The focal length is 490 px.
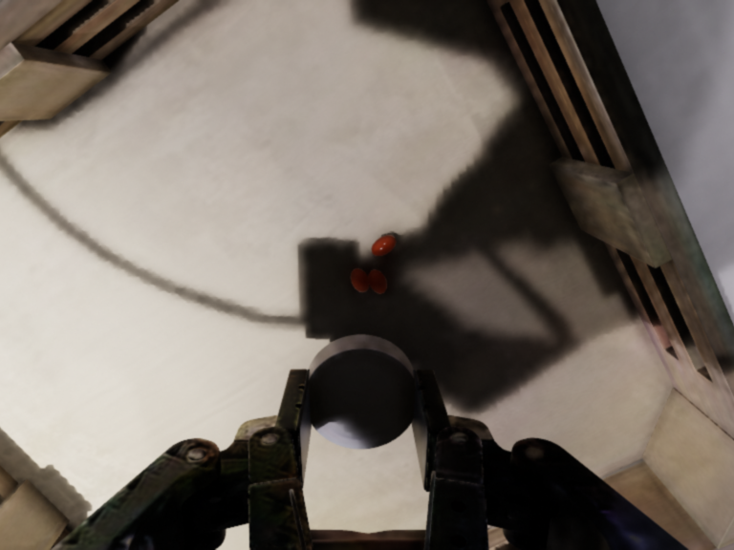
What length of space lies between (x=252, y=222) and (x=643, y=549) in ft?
0.509

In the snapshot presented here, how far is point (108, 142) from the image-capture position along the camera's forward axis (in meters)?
0.180

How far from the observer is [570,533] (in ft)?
0.371

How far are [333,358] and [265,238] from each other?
0.060 metres

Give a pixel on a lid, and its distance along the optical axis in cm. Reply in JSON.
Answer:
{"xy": [381, 390], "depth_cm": 16.7}

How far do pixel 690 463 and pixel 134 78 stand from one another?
26.1 cm

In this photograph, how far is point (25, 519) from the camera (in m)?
0.216

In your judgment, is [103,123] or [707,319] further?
[103,123]

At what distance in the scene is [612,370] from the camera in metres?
0.216

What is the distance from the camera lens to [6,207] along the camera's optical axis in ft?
0.611

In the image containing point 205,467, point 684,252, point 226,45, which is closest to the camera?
point 205,467

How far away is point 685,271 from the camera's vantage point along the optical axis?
5.89 inches

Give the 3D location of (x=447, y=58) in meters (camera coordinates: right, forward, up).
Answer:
(0.028, 0.175, 0.077)

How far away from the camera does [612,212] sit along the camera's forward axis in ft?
0.509

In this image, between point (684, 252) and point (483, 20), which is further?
point (483, 20)

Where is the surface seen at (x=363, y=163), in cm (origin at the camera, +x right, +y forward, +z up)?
(-0.2, 18.5, 4.2)

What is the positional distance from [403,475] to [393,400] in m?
0.081

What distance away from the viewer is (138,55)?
0.171m
